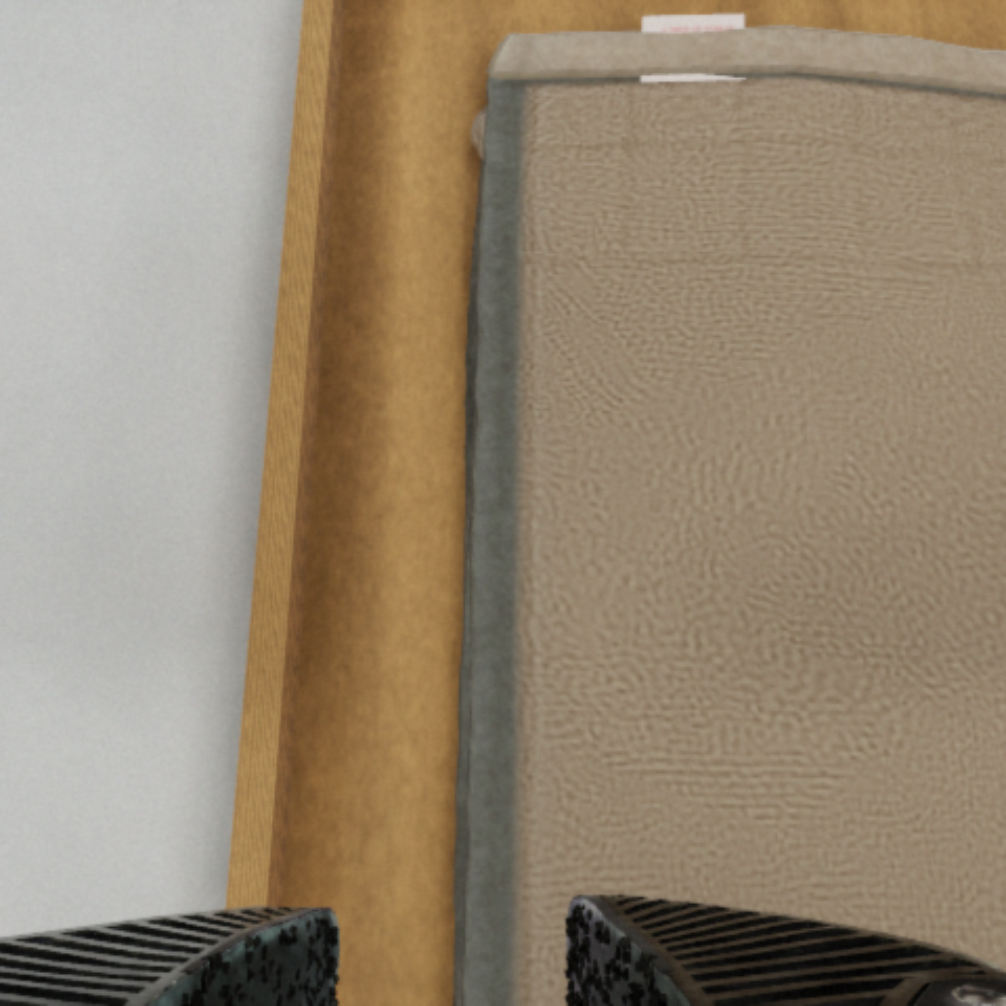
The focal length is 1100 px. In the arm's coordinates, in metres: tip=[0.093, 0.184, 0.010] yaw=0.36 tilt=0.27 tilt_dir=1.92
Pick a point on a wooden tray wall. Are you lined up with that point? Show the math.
Wooden tray wall: pixel (265, 640)
Going straight down, the gripper lands at: (477, 940)
Error right in the picture ~ -0.045 m
Error up in the picture ~ 0.060 m
Picture right, in the arm's axes = (cos(yaw), sin(yaw)) = (cos(0.36), sin(0.36)) = (0.936, 0.352)
Picture up, in the arm's axes = (-sin(yaw), cos(yaw)) = (-0.352, 0.936)
Move = error right * picture right + error up * picture up = -0.045 * (0.936, 0.352) + 0.060 * (-0.352, 0.936) = (-0.063, 0.040) m
Target = tip + move = (0.093, 0.184) + (-0.063, 0.040) = (0.030, 0.224) m
Length of the move = sqrt((-0.063)**2 + 0.040**2) = 0.075 m
Lined up (within 0.02 m)? 0.075 >= 0.02, so no
